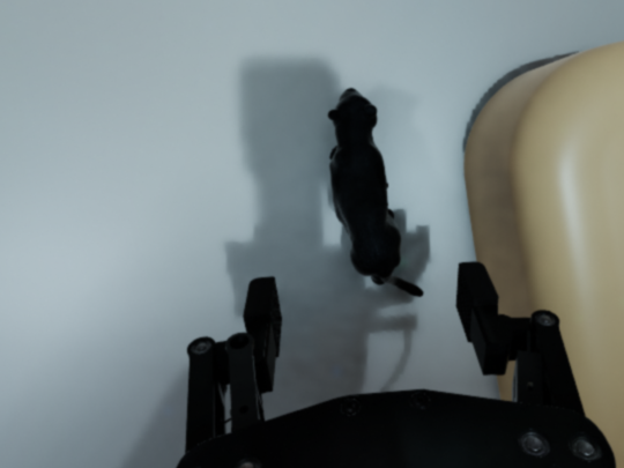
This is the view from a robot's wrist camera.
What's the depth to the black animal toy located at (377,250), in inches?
Roughly 8.8 in from the viewpoint.
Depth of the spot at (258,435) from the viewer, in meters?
I'd say 0.115 m.
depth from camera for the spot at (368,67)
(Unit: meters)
Its depth is about 0.265 m.
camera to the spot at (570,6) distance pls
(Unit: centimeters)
It's 25.5 cm away.
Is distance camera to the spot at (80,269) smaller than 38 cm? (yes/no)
Yes.
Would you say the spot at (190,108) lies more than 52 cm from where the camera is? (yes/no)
No.
